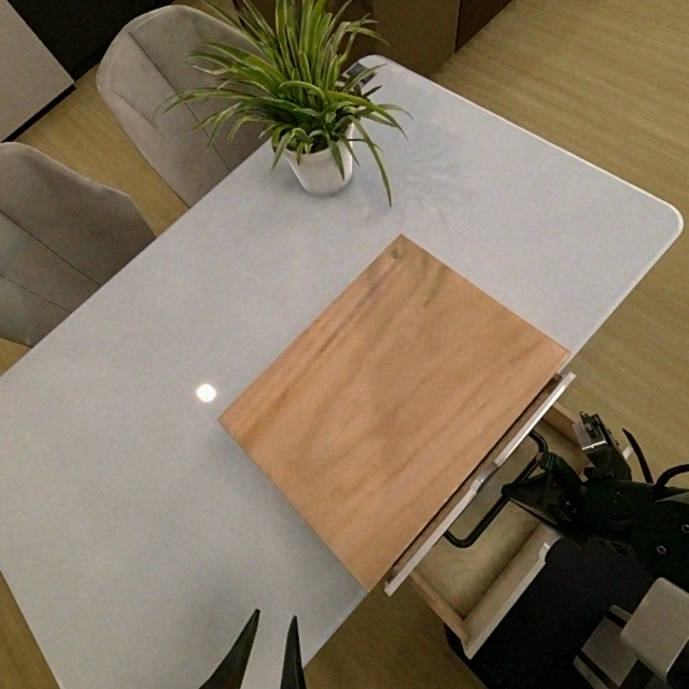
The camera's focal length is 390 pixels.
Operator: Quick one: how much further out is point column 516, row 659 than the wooden drawer cabinet located at column 462, row 408?
Robot: 471 mm
Operator: Guess how far point column 448, row 615 is from the lens.
Robot: 480 mm
Operator: From where this photo was taken, how far away is the green spider plant located at column 324, row 141?
Robot: 746 mm
